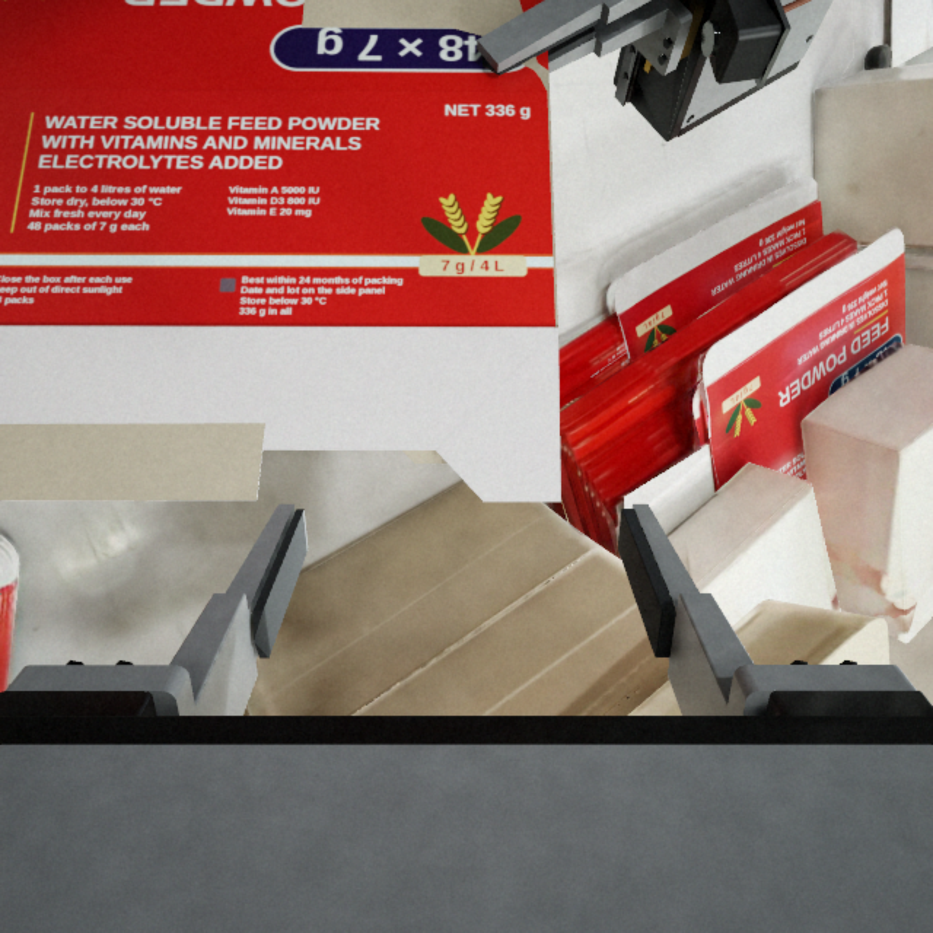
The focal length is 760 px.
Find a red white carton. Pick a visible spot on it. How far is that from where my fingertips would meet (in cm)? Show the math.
Where the fingertips would meet: pixel (463, 528), depth ≈ 19.9 cm
Red white carton: pixel (806, 340), depth ≈ 56.0 cm
Ahead = object depth − fingertip depth = 56.0 − 19.9 = 36.1 cm
Right of the fingertips ≈ 25.1 cm
Down from the fingertips ≈ -10.9 cm
Total distance = √(ahead² + right² + down²) = √(36.1² + 25.1² + (-10.9)²) = 45.3 cm
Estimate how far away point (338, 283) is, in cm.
25.3
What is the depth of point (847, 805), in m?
0.09
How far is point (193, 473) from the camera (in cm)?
23.5
